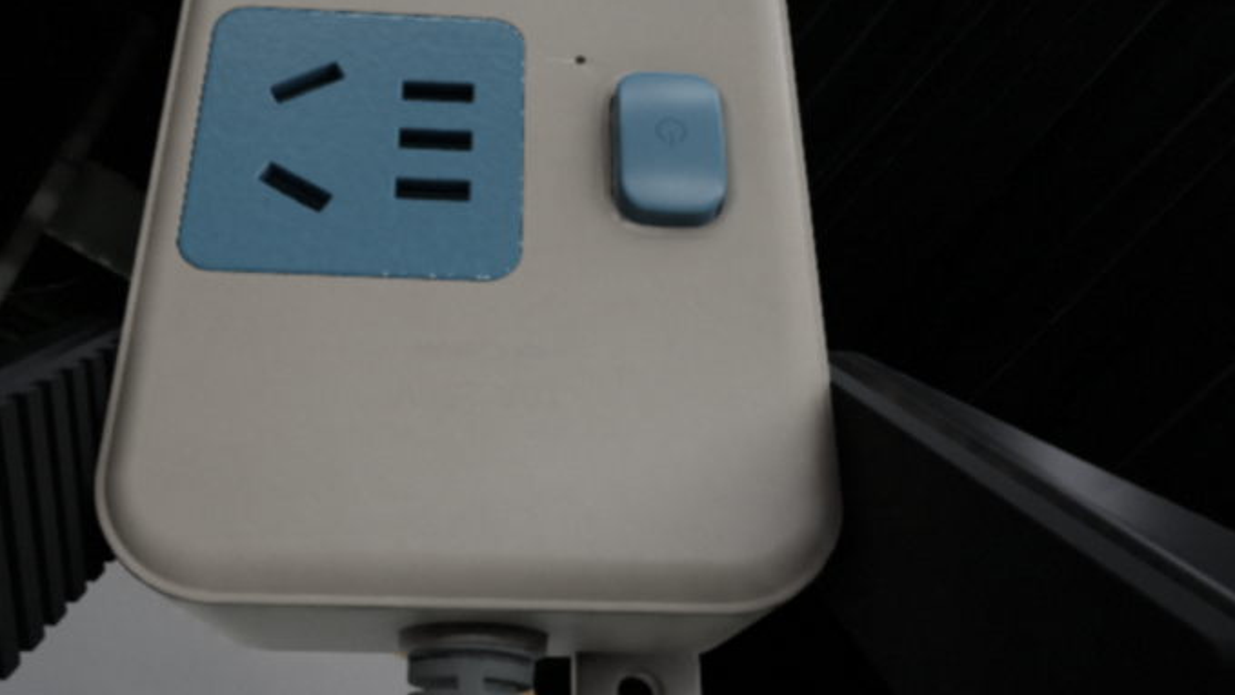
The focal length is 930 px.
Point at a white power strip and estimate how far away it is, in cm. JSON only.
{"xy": [321, 423], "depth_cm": 8.5}
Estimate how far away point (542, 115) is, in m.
0.099
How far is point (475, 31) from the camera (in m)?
0.103
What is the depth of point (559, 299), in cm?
9.1
